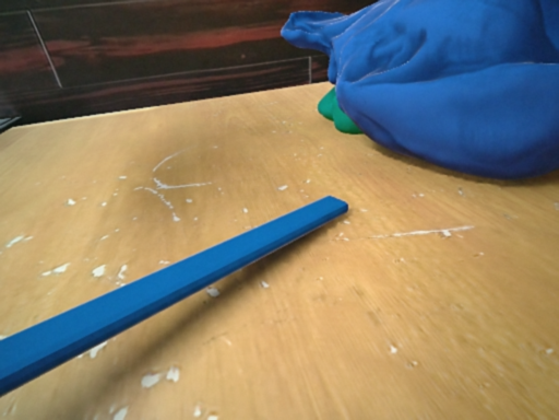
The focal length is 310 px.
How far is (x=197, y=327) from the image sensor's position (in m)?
0.132

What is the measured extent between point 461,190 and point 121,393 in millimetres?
219

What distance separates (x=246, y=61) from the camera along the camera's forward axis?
581 mm

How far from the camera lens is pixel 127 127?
40.6 centimetres

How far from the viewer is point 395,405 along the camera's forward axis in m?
0.100

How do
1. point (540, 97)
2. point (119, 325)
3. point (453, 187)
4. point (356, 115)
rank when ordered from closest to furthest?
1. point (119, 325)
2. point (540, 97)
3. point (453, 187)
4. point (356, 115)

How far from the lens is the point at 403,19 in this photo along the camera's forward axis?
21.5 cm

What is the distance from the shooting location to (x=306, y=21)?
309 mm

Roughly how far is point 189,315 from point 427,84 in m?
0.188

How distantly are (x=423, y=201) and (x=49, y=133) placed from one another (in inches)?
18.26

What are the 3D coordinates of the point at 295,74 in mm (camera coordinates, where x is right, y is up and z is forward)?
(32, 272, 616)

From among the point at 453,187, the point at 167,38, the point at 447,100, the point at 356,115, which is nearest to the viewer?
the point at 447,100

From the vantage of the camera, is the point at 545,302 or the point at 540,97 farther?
the point at 540,97

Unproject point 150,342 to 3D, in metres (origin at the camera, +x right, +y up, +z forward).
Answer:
(-0.054, -0.055, 0.127)

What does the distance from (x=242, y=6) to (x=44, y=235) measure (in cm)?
50.8

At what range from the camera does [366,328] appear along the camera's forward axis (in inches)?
4.90

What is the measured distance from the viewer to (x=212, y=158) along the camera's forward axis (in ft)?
0.963

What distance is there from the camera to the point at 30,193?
10.21 inches

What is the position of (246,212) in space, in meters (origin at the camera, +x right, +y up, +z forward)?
(-0.023, -0.002, 0.207)

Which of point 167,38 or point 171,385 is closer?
point 171,385

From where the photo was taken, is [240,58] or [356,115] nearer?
[356,115]

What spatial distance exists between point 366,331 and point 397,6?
23.2 cm

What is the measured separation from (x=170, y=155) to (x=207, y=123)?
106mm
